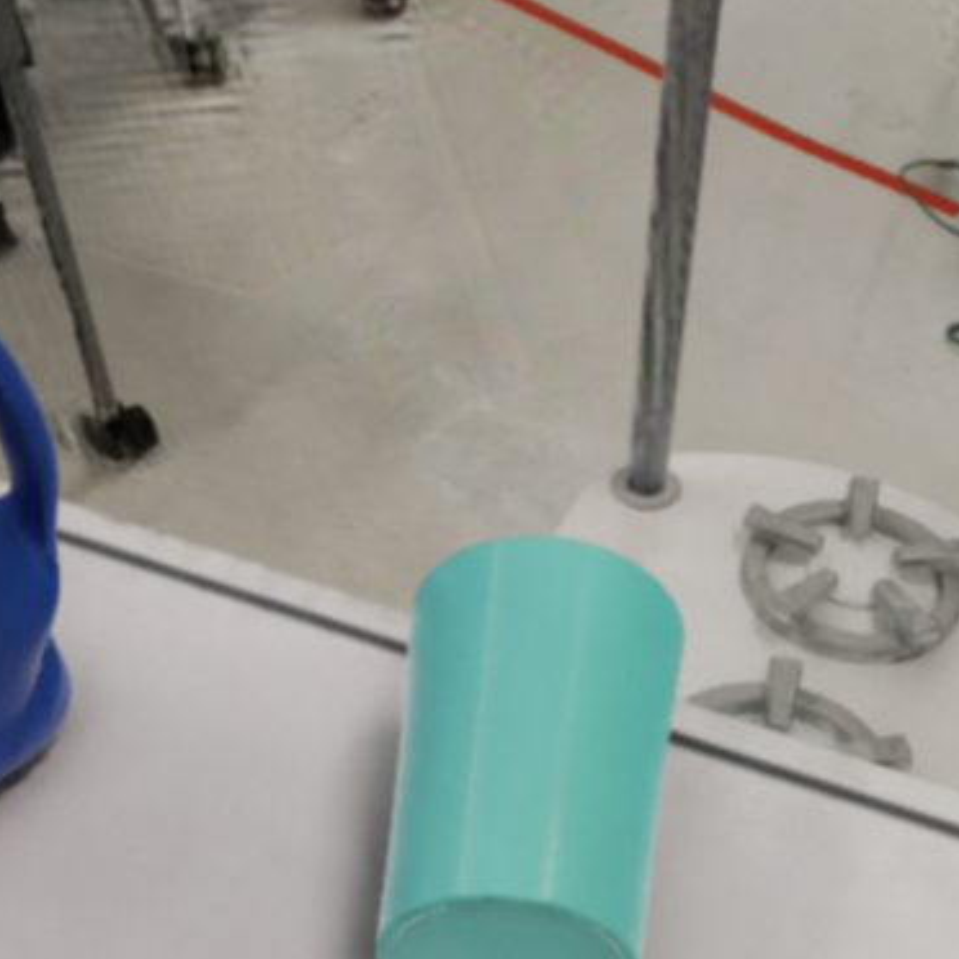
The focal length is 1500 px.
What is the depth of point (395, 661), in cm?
29.4
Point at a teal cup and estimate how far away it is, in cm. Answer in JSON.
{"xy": [552, 893], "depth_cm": 21.1}
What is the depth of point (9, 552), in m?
0.247
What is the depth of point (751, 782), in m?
0.280
